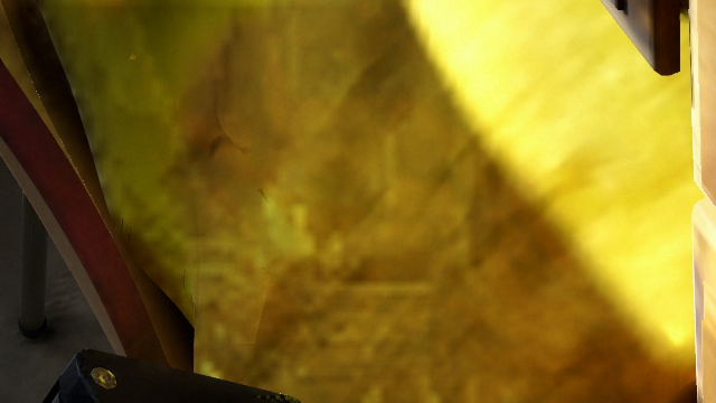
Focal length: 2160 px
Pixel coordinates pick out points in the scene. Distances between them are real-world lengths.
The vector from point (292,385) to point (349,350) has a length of 2.3 centimeters.
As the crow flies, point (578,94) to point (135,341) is 14.7 centimeters.
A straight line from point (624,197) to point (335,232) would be 8.5 centimeters long.
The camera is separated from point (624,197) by 62.1 centimeters.
